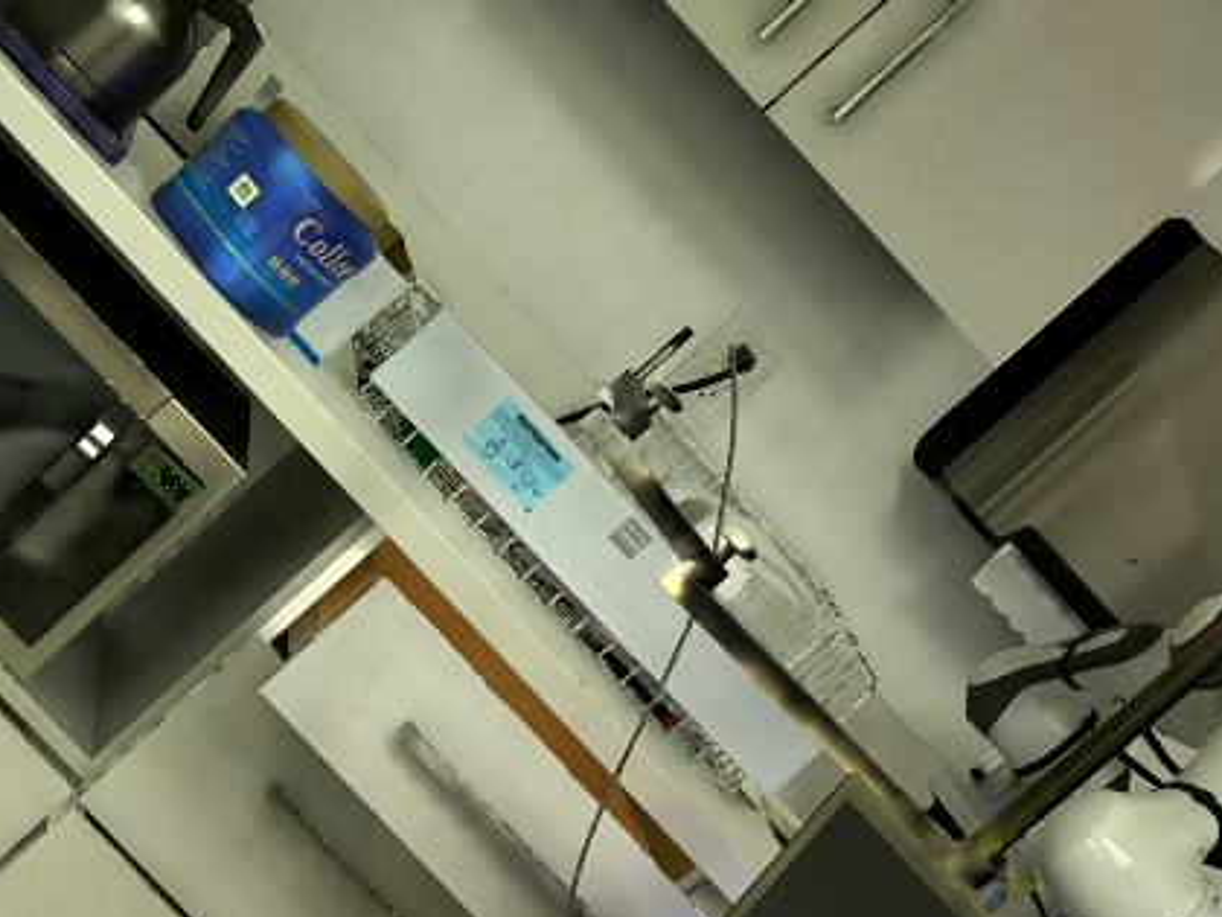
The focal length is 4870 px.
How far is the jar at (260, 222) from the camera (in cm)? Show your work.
True size ≈ 17.5 cm
Edge pixels: (197, 154), (328, 296)
Apparent size = √((328 - 197)² + (296 - 154)²) = 193 px
Distance from the camera = focal length · true size / apparent size = 4870 · 17.5 / 193 = 441.6 cm
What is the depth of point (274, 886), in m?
4.53
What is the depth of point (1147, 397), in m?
4.85
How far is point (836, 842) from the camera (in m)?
3.64
